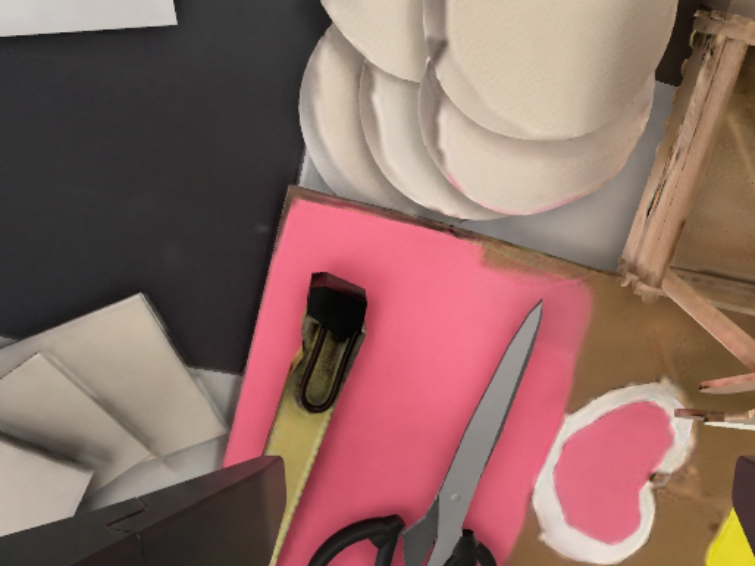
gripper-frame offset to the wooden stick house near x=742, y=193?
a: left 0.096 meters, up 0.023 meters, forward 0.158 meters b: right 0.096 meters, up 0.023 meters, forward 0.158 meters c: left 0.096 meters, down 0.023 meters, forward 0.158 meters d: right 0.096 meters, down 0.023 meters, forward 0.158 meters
b
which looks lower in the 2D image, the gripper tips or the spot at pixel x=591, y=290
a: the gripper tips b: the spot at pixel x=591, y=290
a
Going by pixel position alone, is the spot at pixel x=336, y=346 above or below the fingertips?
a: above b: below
a
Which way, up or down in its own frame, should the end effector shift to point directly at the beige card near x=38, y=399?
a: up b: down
b
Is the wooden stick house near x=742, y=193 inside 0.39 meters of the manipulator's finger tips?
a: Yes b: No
a
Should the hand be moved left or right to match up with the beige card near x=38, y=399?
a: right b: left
b
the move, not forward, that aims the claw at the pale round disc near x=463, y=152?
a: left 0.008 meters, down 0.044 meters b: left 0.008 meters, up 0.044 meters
b
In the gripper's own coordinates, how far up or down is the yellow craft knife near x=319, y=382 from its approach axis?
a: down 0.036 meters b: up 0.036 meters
a
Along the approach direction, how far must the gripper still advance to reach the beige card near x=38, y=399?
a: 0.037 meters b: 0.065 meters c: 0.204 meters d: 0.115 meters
d
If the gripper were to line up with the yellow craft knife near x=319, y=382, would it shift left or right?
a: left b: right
a
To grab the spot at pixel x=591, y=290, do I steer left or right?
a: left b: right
b
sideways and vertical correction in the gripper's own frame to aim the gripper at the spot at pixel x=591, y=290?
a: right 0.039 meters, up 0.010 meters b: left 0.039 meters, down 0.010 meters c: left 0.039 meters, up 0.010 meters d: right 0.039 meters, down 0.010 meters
d
